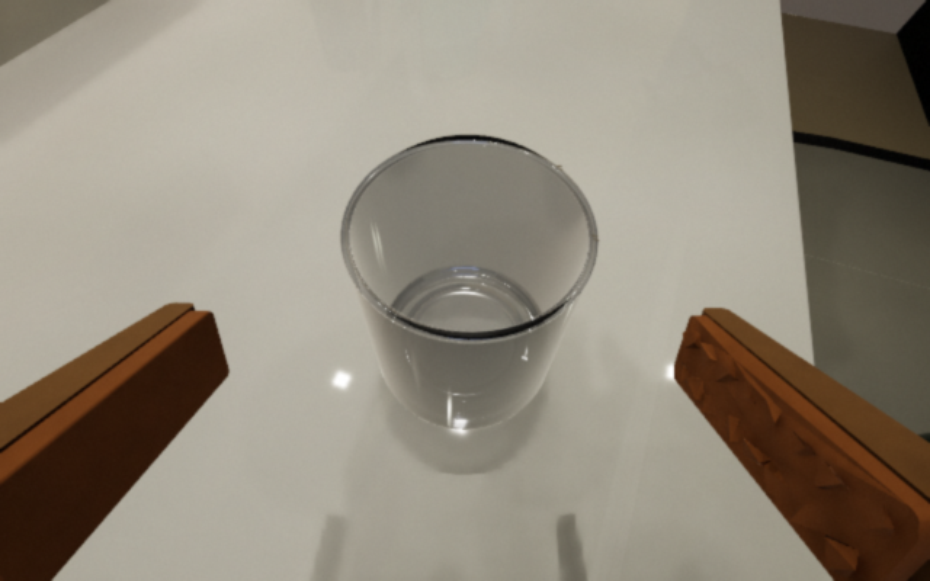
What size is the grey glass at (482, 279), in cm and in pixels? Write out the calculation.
Physical size ≈ 9.9 cm
Opposite edges: (434, 138), (526, 405)
Size in pixels = √((526 - 434)² + (405 - 138)²) = 282 px
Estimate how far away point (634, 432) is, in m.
0.17
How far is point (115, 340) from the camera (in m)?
0.05
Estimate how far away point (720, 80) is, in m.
0.30
